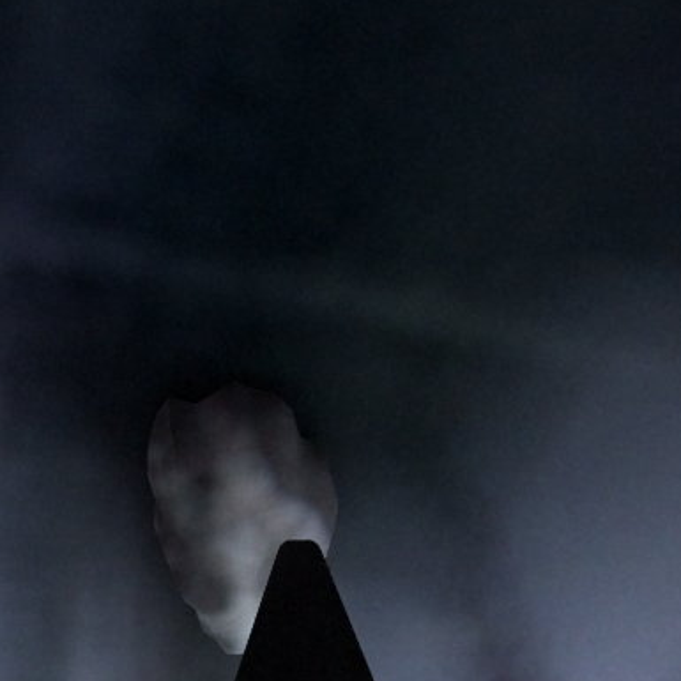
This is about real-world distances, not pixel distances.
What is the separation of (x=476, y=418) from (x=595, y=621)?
0.245ft

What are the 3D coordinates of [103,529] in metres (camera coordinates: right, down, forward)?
(-0.036, 0.029, 0.127)

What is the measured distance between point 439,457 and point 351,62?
0.216ft

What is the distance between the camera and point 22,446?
0.11m

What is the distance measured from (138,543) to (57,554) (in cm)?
1.2

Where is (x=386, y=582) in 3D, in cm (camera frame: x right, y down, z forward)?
(0.8, 4.4, 15.3)

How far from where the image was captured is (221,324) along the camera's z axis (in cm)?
10.8

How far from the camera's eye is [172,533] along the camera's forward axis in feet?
0.39

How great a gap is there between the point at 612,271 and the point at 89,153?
0.229 feet

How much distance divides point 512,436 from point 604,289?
0.03 m

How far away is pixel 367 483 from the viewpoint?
134 millimetres

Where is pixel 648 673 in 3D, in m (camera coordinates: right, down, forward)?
(0.071, 0.077, 0.200)

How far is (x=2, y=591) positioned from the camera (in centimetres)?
13.1

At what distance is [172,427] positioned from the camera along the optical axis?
4.29 inches

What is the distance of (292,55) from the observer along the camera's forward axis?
0.290ft

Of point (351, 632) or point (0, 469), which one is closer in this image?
point (351, 632)

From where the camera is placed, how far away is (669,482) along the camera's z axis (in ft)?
0.50

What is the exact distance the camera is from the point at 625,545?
6.41 inches
